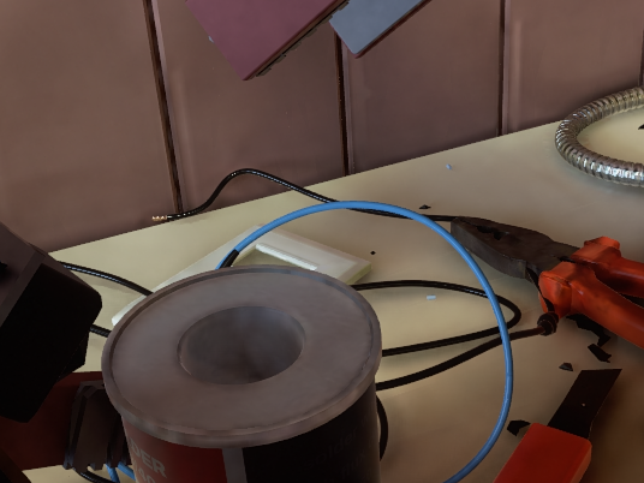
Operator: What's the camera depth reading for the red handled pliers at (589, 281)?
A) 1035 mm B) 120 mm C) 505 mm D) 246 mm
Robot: C
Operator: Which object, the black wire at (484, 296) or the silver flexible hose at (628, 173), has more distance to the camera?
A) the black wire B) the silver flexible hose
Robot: B
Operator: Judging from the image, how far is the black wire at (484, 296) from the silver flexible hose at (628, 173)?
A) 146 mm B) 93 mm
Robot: A
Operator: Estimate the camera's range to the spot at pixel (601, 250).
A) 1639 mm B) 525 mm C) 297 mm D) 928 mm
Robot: B
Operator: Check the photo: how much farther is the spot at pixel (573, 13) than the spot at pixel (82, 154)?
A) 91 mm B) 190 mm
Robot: A
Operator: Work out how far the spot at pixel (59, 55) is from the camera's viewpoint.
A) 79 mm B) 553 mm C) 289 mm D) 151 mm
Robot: B
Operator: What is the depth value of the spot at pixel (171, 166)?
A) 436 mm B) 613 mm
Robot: B
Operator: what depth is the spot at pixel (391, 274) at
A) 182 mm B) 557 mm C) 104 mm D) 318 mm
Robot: B
